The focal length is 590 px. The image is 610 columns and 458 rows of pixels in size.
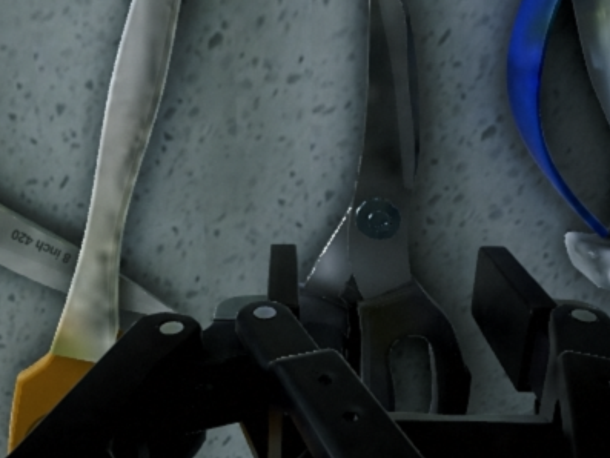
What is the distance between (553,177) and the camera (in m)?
0.206

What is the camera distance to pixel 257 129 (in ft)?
0.708

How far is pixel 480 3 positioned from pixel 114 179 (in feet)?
0.458

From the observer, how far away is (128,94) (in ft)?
0.630

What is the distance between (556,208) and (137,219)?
0.161 m

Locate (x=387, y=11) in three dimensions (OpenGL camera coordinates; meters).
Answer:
(0.027, 0.072, -0.194)

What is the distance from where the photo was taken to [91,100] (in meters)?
0.210

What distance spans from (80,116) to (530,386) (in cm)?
17.1

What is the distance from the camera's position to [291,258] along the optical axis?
15.2 centimetres

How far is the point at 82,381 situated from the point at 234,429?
0.175 metres

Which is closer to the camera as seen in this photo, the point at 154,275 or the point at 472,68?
the point at 472,68

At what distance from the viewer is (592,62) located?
204mm

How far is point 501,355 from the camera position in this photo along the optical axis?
5.83 inches

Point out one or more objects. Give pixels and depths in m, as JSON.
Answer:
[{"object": "black handled poultry shears", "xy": [364, 346], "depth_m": 0.232}]

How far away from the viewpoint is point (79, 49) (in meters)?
0.204

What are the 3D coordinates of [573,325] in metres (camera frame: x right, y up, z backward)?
(0.053, -0.019, -0.120)

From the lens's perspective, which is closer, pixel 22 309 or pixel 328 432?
pixel 328 432

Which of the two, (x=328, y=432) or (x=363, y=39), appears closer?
(x=328, y=432)
